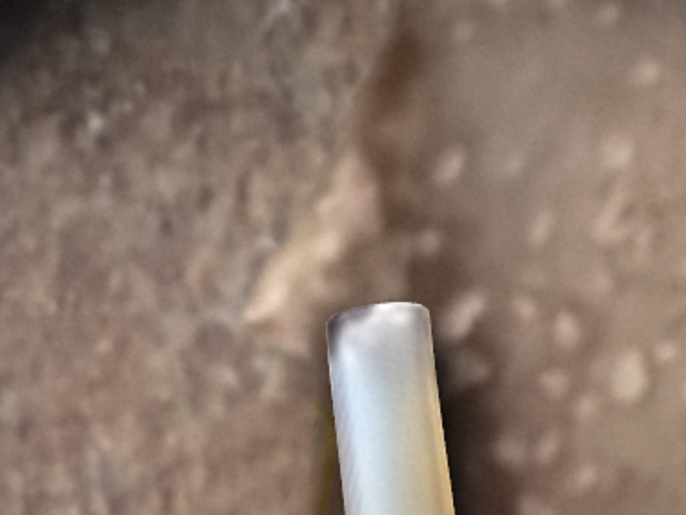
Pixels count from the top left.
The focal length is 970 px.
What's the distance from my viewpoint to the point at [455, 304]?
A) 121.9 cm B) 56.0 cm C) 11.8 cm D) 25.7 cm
C
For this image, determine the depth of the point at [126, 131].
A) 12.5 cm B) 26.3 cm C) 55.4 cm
A
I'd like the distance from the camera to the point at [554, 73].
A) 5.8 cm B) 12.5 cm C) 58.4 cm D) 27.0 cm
B
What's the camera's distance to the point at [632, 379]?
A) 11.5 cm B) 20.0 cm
A
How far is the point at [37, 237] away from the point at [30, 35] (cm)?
2.7 cm
